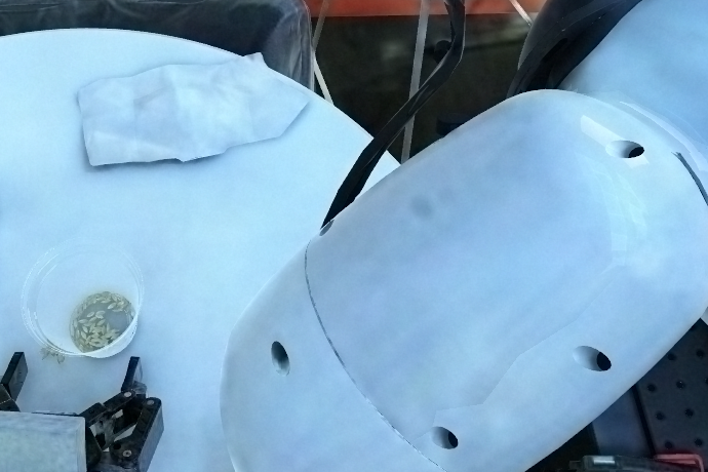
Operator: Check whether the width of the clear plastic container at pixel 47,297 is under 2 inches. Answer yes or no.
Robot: No
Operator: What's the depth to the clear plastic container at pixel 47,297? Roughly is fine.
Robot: 29 inches
